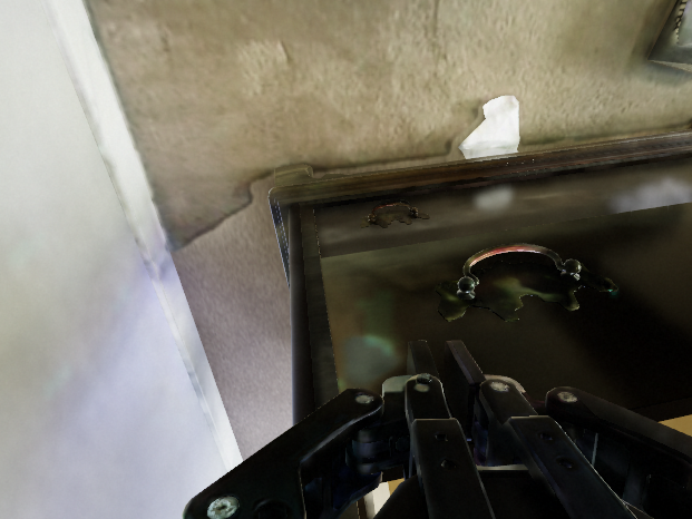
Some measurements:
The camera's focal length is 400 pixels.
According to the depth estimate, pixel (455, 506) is 7 cm from the camera.
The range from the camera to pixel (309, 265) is 47 cm.
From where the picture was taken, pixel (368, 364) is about 18 cm away.
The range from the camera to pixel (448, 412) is 11 cm.
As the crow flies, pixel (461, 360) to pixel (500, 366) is 4 cm.
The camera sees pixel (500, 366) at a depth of 17 cm.
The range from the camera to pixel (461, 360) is 14 cm.
